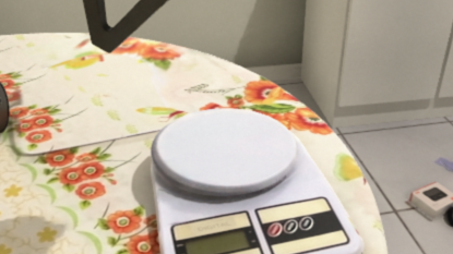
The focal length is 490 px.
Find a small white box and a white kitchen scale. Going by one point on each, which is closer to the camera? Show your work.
Small white box: at (429, 204), depth: about 147.3 cm
White kitchen scale: at (207, 207), depth: about 42.2 cm
Compare the depths: 42.2 < 147.3
Closer to the camera: white kitchen scale
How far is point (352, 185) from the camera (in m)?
0.482
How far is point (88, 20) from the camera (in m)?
0.288
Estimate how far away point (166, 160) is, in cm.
45.2
